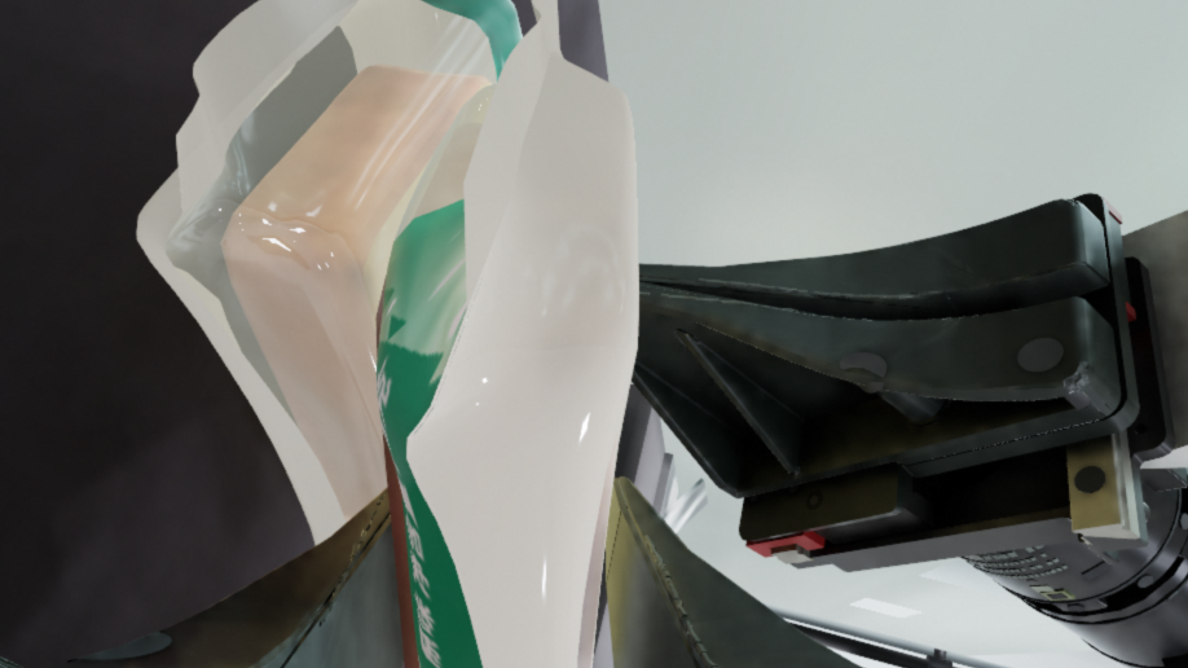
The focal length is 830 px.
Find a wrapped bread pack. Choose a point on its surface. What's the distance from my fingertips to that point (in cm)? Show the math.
Where the fingertips would meet: pixel (514, 467), depth ≈ 14.4 cm
Wrapped bread pack: pixel (526, 493), depth ≈ 9.4 cm
Ahead = object depth - fingertip depth = 9.4 - 14.4 = -5.0 cm
Right of the fingertips ≈ 0.3 cm
Down from the fingertips ≈ -0.5 cm
Total distance = √(ahead² + right² + down²) = √((-5.0)² + 0.3² + (-0.5)²) = 5.0 cm
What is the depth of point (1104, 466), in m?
0.160
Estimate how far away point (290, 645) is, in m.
0.078
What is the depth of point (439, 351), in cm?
7.5
